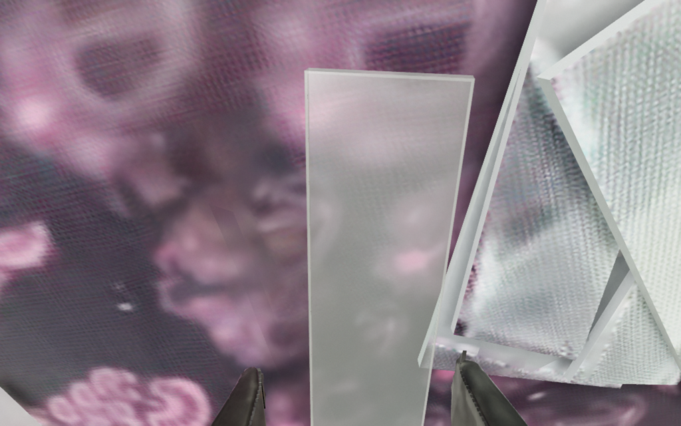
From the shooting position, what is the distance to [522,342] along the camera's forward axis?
9.4 centimetres

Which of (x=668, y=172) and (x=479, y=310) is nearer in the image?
(x=668, y=172)

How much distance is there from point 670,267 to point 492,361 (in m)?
0.040

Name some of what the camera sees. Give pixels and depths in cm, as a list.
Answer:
- clear glass strip [398,222]: 8.3 cm

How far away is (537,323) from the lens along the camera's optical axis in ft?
0.300

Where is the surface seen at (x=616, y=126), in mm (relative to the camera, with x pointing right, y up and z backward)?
(38, 12, -63)

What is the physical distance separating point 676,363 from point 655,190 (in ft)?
0.166

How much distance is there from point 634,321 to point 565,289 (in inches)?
0.64

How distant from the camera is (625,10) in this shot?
0.064 metres

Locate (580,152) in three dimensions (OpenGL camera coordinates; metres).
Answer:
(0.034, 0.009, -0.065)

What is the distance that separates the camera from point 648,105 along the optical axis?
62 mm

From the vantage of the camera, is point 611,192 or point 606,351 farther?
point 606,351

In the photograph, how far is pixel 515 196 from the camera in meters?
0.078

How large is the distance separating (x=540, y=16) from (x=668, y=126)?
2.4 cm

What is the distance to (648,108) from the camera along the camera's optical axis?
0.063 m

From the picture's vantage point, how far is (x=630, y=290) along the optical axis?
0.281 feet

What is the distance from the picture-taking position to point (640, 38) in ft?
0.189
